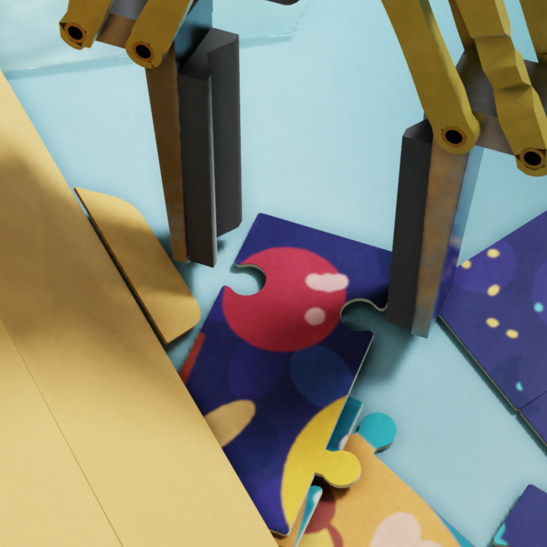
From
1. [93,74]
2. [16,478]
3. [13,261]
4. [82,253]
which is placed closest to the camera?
[16,478]

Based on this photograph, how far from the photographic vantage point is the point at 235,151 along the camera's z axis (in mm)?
403

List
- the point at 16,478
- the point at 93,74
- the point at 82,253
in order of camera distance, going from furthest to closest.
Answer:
1. the point at 93,74
2. the point at 82,253
3. the point at 16,478

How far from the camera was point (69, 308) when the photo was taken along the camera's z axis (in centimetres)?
38.2

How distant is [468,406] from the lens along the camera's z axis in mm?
405

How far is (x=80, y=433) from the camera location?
0.347 meters

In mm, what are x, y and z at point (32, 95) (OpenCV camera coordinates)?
(-74, -55, 459)

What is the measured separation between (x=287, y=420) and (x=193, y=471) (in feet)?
0.121

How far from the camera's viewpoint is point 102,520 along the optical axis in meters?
0.332

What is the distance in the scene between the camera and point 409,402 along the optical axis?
16.01 inches

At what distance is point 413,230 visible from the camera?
1.220ft

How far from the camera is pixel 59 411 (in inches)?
13.67

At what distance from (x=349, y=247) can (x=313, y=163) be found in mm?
33

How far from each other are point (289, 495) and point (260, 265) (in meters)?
0.071

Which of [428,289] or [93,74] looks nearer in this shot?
[428,289]

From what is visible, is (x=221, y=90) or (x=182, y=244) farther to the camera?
(x=182, y=244)

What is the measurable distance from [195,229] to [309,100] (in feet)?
0.233

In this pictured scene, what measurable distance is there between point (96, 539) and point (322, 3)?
0.208 meters

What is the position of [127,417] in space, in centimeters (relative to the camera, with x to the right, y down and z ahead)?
(-3.6, 3.5, 36.7)

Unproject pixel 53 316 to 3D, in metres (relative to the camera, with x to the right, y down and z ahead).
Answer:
(-0.055, 0.011, 0.374)

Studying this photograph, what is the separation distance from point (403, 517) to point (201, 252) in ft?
0.297

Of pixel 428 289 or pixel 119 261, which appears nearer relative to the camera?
pixel 428 289

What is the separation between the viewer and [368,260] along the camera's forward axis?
421mm
